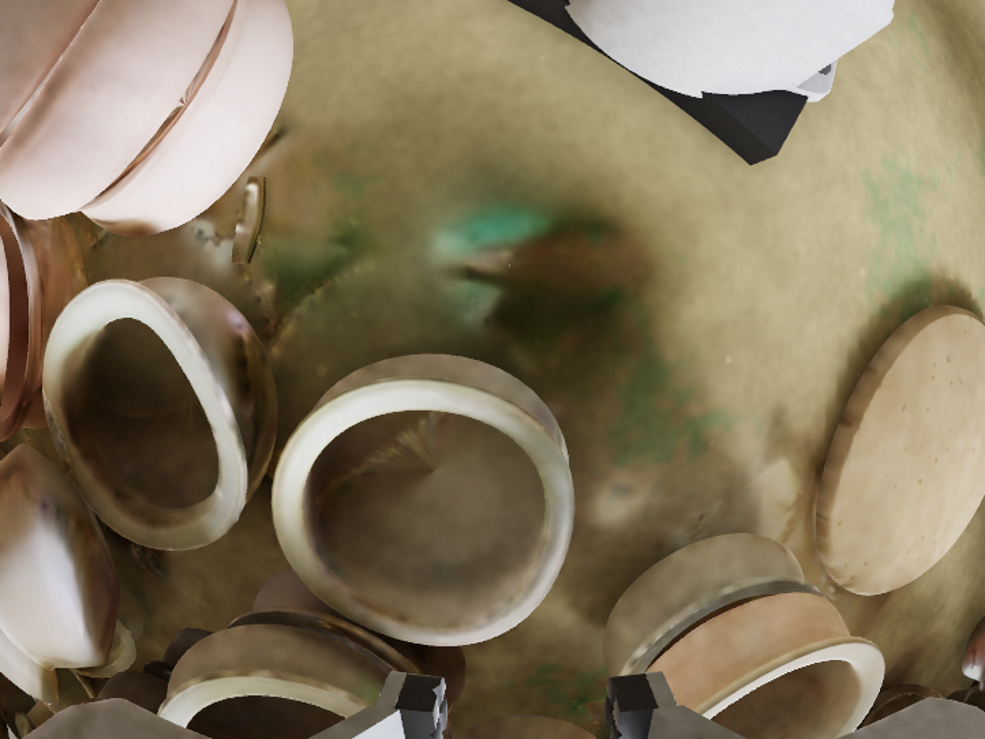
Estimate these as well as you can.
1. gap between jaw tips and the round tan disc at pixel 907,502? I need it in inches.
Around 12.1 inches.
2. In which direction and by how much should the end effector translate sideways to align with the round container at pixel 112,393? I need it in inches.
Left: 9.5 inches.
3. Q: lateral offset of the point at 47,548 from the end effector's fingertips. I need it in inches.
Left: 8.3 inches.
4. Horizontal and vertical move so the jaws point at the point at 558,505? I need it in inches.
Right: 0.5 inches, up: 1.3 inches.
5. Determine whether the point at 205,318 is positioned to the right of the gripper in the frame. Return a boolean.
False
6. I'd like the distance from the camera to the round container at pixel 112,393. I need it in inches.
Around 7.6 inches.
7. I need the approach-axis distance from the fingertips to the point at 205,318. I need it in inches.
Around 2.8 inches.
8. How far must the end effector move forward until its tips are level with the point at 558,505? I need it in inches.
Around 2.8 inches.
